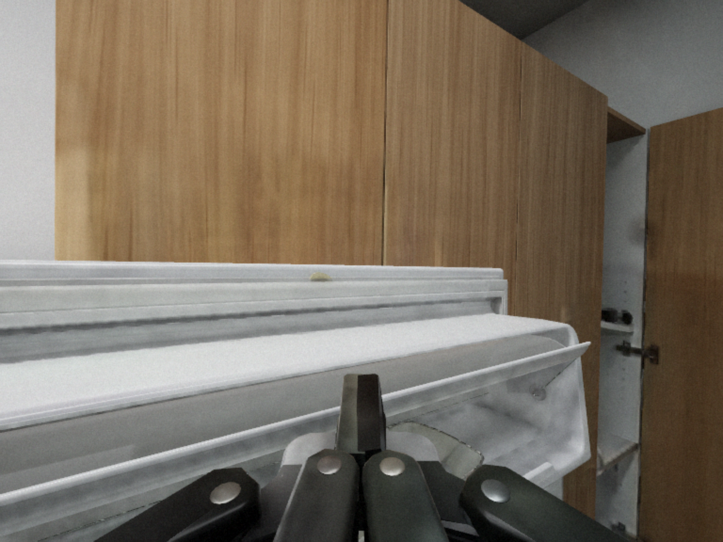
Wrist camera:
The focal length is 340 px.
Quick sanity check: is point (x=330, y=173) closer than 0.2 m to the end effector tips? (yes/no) No.
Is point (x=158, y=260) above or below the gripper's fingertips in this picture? Above.
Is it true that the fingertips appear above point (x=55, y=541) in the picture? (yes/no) Yes.
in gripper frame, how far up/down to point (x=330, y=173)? 0.110 m up.
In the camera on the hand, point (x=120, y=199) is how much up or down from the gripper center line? 0.073 m up.
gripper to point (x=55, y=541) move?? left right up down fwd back 0.167 m left, 0.115 m down, 0.050 m forward.
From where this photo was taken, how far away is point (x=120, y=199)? 0.339 m.
